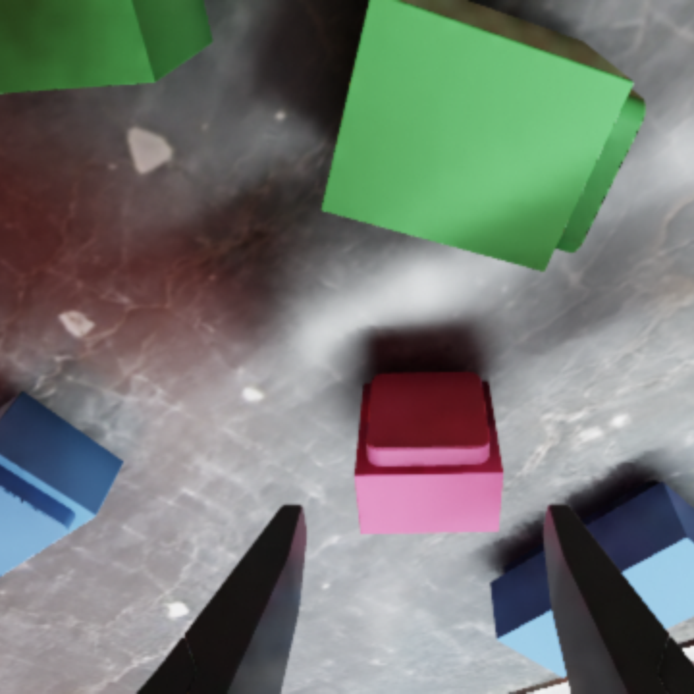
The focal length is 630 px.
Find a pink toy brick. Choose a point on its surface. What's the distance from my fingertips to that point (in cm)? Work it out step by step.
Where the fingertips would meet: at (425, 520), depth ≈ 13.3 cm
Pink toy brick: at (453, 467), depth ≈ 13.5 cm
Ahead = object depth − fingertip depth = 13.5 − 13.3 = 0.2 cm
Right of the fingertips ≈ 0.6 cm
Down from the fingertips ≈ -1.1 cm
Total distance = √(ahead² + right² + down²) = √(0.2² + 0.6² + (-1.1)²) = 1.3 cm
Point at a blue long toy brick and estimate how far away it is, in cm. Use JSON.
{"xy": [29, 507], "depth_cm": 14.9}
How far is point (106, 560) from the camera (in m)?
0.20
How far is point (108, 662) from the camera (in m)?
0.23
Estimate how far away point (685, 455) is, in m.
0.17
